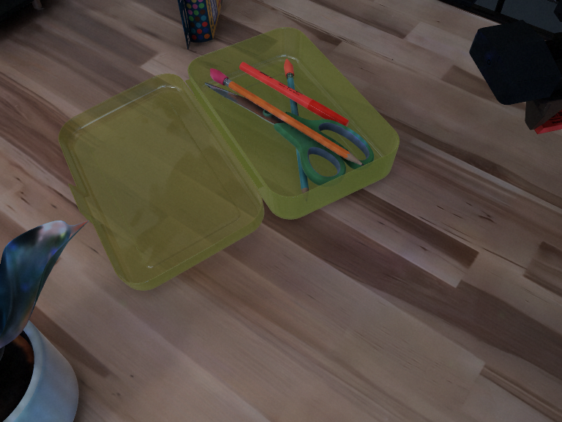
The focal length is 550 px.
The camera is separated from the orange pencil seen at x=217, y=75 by 577mm.
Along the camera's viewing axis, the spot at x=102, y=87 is 622mm out.
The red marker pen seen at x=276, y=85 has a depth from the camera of 584mm.
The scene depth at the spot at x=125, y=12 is 704mm.
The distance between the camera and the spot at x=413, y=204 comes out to 517mm.
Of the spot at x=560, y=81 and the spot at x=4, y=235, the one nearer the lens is the spot at x=560, y=81.
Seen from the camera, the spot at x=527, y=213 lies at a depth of 508mm.
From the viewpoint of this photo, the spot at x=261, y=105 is 558mm away.
